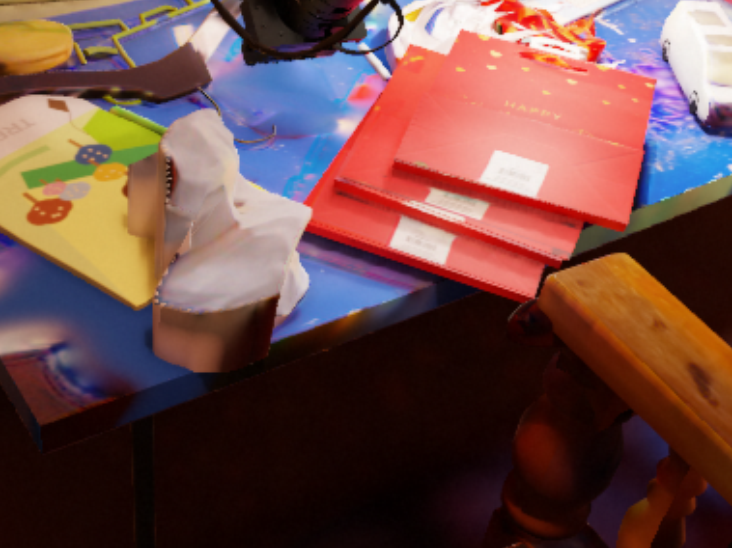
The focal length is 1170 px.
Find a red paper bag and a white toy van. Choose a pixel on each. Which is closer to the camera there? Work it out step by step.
Red paper bag: at (510, 122), depth ≈ 102.0 cm
White toy van: at (703, 27), depth ≈ 118.5 cm
Compare the depths: 102.0 < 118.5
Closer: red paper bag
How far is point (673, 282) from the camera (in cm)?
175.6
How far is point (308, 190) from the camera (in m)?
1.015
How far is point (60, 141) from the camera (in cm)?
100.1
